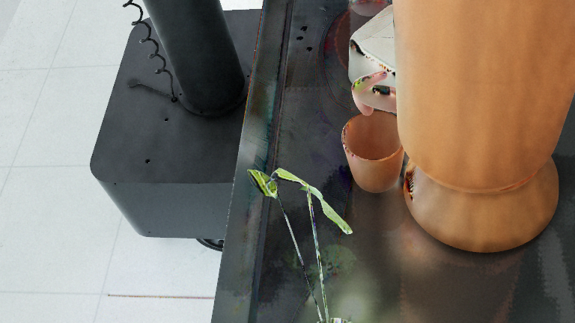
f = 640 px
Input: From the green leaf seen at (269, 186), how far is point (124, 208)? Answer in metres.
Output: ~1.00 m
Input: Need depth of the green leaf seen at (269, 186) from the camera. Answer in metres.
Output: I'd say 0.72 m.
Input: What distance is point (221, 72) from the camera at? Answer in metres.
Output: It's roughly 1.51 m from the lens.
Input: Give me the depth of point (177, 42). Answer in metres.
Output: It's roughly 1.41 m from the lens.
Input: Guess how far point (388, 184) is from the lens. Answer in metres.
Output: It's 0.79 m away.
